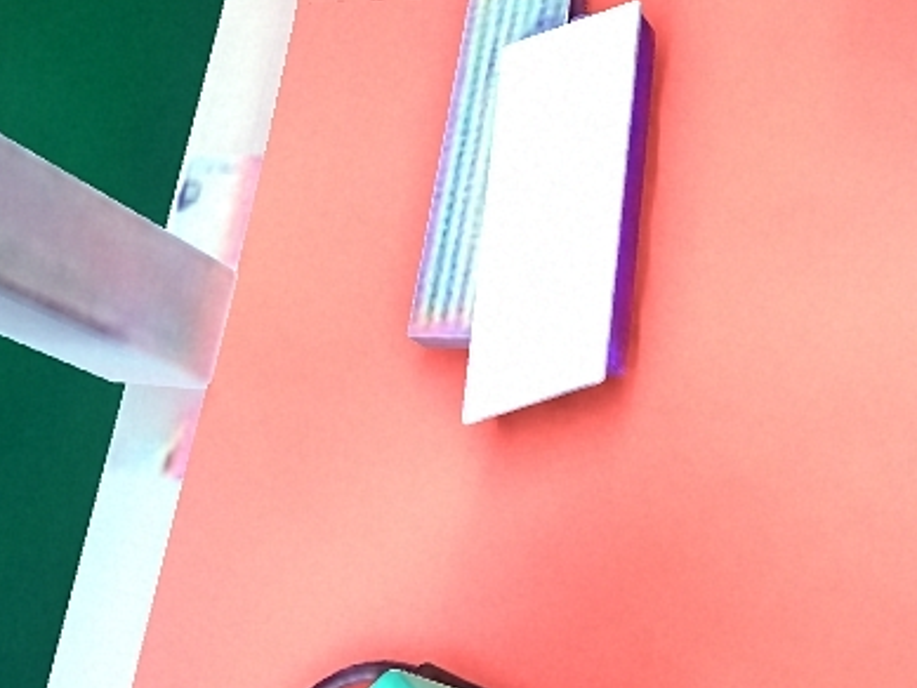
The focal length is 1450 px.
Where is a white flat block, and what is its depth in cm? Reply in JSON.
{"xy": [564, 151], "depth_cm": 32.5}
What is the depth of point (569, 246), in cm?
31.9
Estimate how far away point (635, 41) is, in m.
0.324
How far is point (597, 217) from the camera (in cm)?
31.7
